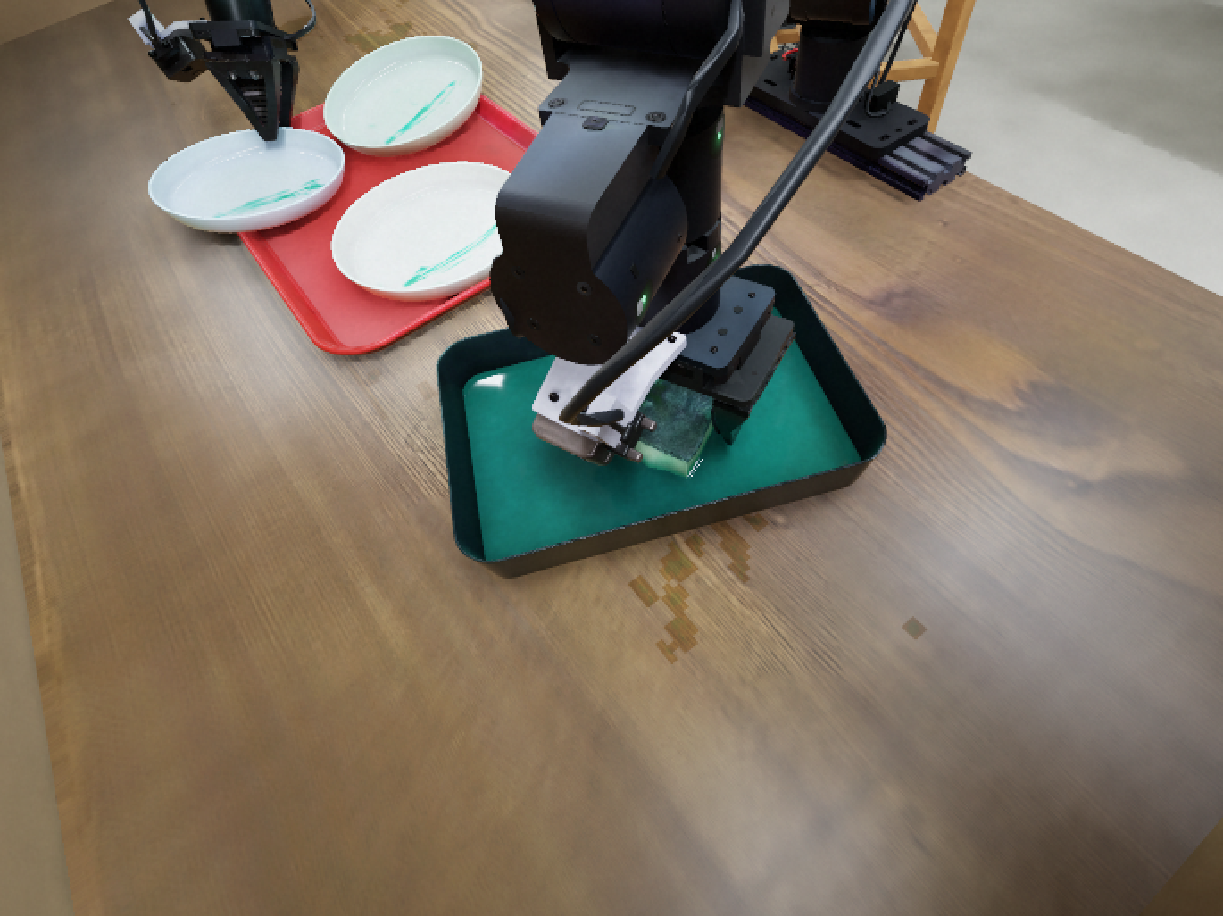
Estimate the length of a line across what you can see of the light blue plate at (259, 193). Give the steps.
Physical size ~ 18.9 cm
Opposite edges: (150, 180), (342, 180)
Size in the image = 342 - 150 = 192 px
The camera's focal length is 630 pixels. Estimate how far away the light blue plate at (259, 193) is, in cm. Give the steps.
Depth = focal length * physical size / size in the image = 630 * 18.9 / 192 = 62.0 cm
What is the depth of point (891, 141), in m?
0.553
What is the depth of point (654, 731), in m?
0.340
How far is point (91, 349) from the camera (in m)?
0.561
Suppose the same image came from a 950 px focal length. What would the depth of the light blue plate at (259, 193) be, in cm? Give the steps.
Depth = focal length * physical size / size in the image = 950 * 18.9 / 192 = 93.5 cm
